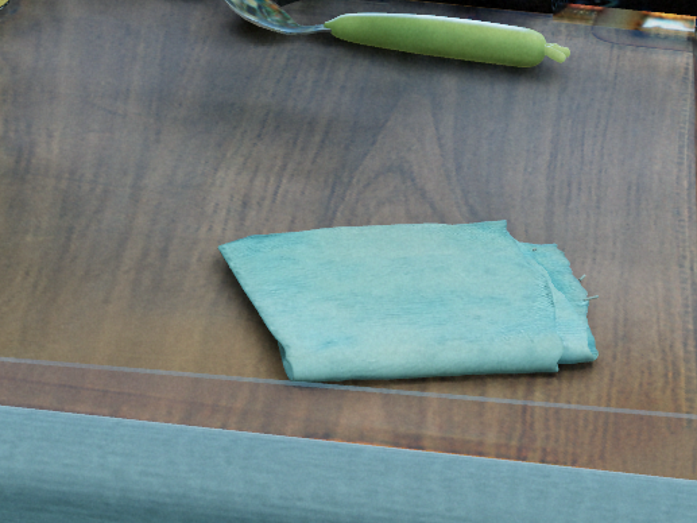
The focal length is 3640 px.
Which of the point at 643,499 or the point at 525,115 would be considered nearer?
the point at 643,499

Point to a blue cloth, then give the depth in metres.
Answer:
[518,316], 1.317 metres

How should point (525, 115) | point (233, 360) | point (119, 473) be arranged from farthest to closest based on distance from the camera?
1. point (525, 115)
2. point (233, 360)
3. point (119, 473)

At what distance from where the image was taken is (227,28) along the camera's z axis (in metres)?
1.550

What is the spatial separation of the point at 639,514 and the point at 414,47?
65.9cm

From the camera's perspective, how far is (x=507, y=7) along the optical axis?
158.8cm

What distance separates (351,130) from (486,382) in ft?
0.678

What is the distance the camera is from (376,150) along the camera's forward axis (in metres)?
1.455

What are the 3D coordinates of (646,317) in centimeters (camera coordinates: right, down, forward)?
(11.0, 2.1, 134.6)

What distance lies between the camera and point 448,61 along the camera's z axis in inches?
60.54

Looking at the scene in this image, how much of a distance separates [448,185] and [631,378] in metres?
0.159

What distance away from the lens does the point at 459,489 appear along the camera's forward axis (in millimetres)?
896

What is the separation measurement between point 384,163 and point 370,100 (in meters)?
0.059

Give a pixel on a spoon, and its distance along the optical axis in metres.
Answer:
(390, 35), 1.532 metres

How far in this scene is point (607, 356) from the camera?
4.321 ft

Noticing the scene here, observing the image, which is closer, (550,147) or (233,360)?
(233,360)

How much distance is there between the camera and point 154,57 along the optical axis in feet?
4.980

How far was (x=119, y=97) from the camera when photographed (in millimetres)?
1480

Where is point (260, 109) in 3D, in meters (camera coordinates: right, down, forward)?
(-0.036, -0.062, 1.480)
